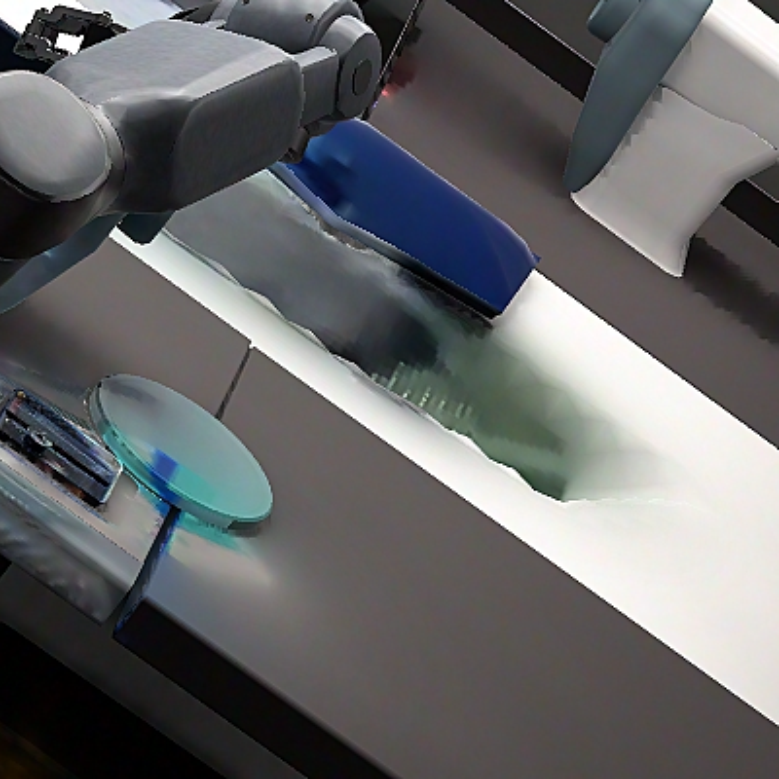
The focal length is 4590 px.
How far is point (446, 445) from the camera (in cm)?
358.2
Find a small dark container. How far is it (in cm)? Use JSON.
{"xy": [69, 454], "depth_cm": 312.2}
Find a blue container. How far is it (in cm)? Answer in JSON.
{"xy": [462, 238], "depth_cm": 383.6}
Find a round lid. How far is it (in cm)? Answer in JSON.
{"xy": [197, 443], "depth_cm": 325.6}
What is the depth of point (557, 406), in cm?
381.3
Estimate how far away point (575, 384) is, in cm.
384.6
